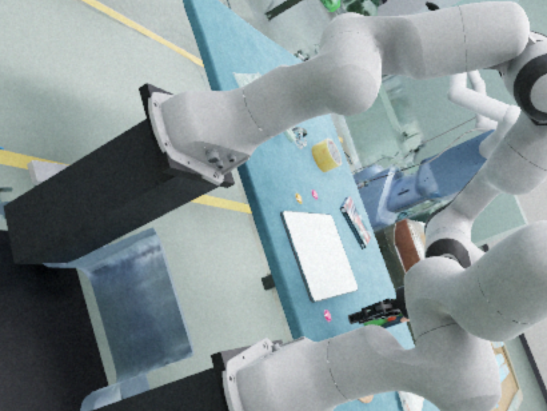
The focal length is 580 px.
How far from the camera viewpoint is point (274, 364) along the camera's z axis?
3.020 feet

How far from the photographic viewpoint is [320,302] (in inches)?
53.40

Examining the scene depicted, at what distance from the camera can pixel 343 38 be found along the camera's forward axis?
97.5 cm

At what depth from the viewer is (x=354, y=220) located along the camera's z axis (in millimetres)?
1739

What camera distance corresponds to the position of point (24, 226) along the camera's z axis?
1305mm

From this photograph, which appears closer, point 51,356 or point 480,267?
point 480,267

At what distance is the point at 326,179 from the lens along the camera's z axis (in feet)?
5.656

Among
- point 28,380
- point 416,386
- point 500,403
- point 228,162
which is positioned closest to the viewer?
point 416,386

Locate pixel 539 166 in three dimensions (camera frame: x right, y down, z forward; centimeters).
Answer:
(47.6, -7.1, 100.9)

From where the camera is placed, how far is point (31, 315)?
1.477 metres

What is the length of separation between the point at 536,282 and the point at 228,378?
1.642 feet

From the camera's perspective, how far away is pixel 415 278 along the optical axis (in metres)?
0.898

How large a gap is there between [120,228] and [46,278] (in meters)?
0.403

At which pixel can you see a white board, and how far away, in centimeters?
(323, 271), 141.7 centimeters

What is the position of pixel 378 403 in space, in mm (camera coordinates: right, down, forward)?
(261, 493, 1400)

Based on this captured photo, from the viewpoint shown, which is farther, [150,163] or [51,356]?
[51,356]

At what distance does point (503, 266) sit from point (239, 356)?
476 mm

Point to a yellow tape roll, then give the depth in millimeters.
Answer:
(331,155), 1685 millimeters

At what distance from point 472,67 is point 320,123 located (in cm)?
95.0
